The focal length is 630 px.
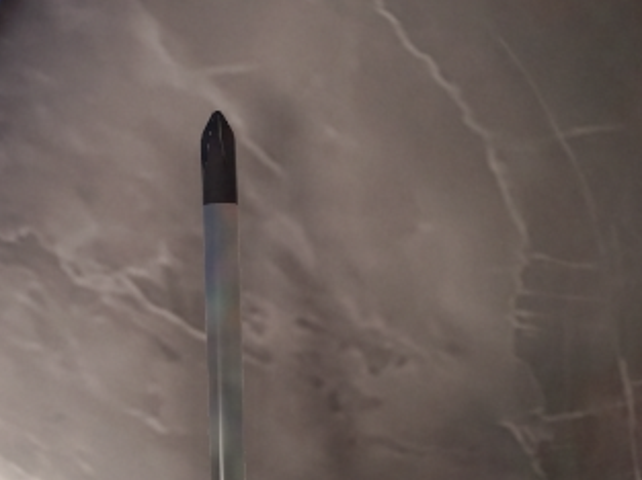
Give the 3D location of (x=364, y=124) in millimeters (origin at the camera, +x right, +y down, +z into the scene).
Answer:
(8, -20, 111)

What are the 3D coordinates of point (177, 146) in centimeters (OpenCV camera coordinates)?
(-2.4, -1.6, 10.5)

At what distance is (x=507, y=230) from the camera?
0.379 feet

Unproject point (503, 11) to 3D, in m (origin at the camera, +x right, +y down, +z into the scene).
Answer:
(0.037, -0.045, 0.116)

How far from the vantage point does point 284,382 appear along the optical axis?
4.25 inches

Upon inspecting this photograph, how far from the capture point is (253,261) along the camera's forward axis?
0.11 metres

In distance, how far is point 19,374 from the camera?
0.10 metres

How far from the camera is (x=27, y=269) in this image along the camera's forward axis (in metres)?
0.10

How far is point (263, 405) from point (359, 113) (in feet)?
0.18

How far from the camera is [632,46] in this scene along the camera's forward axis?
0.399 ft

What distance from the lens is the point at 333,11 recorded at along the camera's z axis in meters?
0.11

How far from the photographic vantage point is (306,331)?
109mm

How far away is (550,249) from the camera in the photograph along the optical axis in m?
0.12

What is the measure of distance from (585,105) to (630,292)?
38mm

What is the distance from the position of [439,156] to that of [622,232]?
0.04m

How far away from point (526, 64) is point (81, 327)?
97 mm
